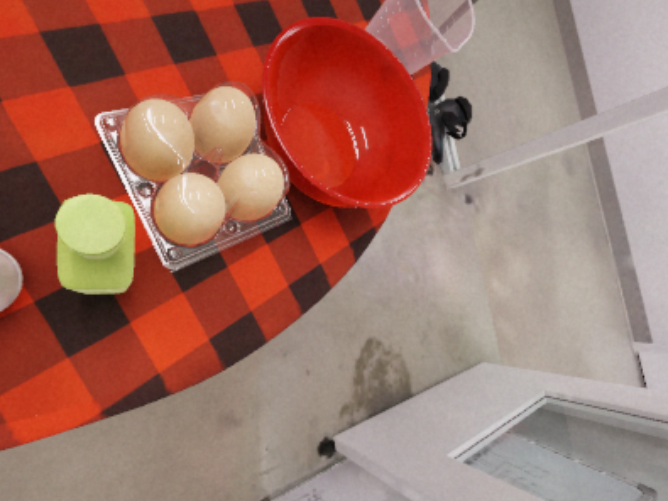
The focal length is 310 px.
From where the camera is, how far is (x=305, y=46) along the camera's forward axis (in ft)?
0.895

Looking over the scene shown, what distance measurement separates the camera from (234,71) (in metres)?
0.266

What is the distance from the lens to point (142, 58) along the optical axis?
21.8 centimetres

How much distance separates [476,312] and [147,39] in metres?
1.774

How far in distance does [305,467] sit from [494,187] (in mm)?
1746

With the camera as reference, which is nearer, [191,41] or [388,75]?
[191,41]

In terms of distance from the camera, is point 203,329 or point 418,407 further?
point 418,407

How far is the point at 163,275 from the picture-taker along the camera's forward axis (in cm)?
20.4

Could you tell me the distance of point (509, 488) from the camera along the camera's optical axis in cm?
83.1

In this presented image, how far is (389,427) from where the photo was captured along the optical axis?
114.2 cm

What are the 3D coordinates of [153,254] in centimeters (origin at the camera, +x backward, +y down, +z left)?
(-20.1, 0.4, 13.4)

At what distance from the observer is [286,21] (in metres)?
0.311

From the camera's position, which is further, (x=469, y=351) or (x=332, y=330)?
(x=469, y=351)

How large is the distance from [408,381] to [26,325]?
1.407 m

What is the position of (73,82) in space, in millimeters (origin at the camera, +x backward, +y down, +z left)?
(-186, -116, 183)

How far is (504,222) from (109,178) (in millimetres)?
2113

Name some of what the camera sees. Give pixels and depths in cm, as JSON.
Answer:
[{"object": "green bottle", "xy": [107, 231], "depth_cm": 9.3}, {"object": "empty red bowl", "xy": [379, 117], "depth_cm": 33.5}, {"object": "clear measuring jug", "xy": [423, 0], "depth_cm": 35.4}]

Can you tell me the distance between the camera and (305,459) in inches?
40.65
